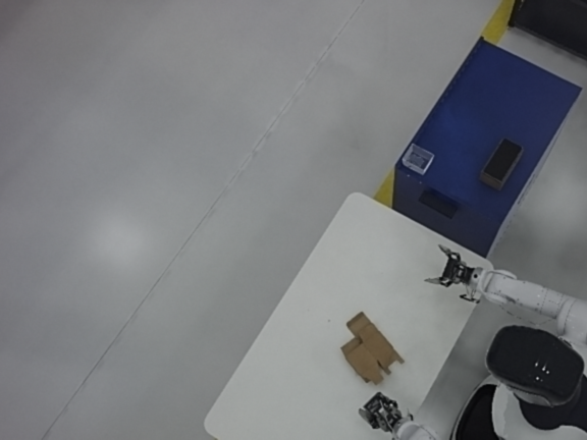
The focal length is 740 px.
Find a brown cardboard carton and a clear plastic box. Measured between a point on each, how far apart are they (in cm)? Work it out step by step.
Brown cardboard carton: at (361, 362), depth: about 247.8 cm
Clear plastic box: at (424, 156), depth: about 259.9 cm
Gap in the image plane: about 73.6 cm
Depth gap = 259.9 - 247.8 = 12.1 cm
Distance = sqrt(gap in the image plane^2 + depth gap^2) = sqrt(73.6^2 + 12.1^2) = 74.6 cm
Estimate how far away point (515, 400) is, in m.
1.860
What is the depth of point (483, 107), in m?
2.676
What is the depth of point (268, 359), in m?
2.514
